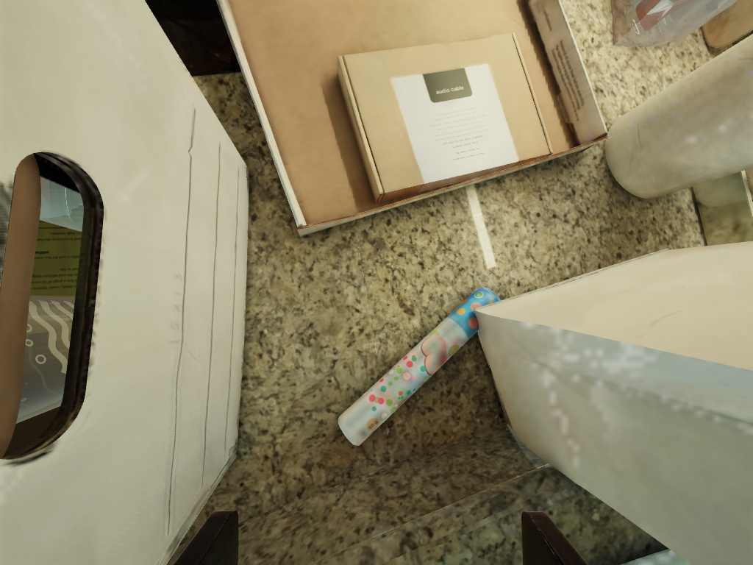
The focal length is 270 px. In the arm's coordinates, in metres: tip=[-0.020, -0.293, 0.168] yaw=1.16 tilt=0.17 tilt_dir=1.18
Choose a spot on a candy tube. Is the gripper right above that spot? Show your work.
Candy tube: pixel (453, 330)
Going straight down, the gripper lands at: (345, 365)
Offset right in the picture: about 0.115 m
Offset up in the picture: about 0.041 m
Picture right, in the arm's axes = (cos(yaw), sin(yaw)) = (cos(1.16), sin(1.16)) = (0.399, 0.917)
Picture up, in the arm's axes = (-sin(yaw), cos(yaw)) = (-0.917, 0.399)
Move = offset right * picture right + offset up * picture up = 0.115 * (0.399, 0.917) + 0.041 * (-0.917, 0.399) = (0.008, 0.122) m
Target = tip + move = (-0.020, -0.293) + (0.008, 0.122) = (-0.012, -0.171) m
Distance to move = sqrt(0.008^2 + 0.122^2) = 0.122 m
Lined up (within 0.02 m)? 0.122 >= 0.02, so no
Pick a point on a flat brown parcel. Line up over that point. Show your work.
Flat brown parcel: pixel (438, 138)
Going straight down, the gripper lands at: (345, 365)
Offset right in the picture: about 0.102 m
Offset up in the picture: about 0.261 m
Picture right, in the arm's axes = (cos(yaw), sin(yaw)) = (cos(1.16), sin(1.16)) = (0.399, 0.917)
Picture up, in the arm's axes = (-sin(yaw), cos(yaw)) = (-0.917, 0.399)
Move = offset right * picture right + offset up * picture up = 0.102 * (0.399, 0.917) + 0.261 * (-0.917, 0.399) = (-0.199, 0.198) m
Target = tip + move = (-0.020, -0.293) + (-0.199, 0.198) = (-0.219, -0.095) m
Distance to move = sqrt((-0.199)^2 + 0.198^2) = 0.281 m
Already lined up (within 0.02 m)? 0.281 >= 0.02, so no
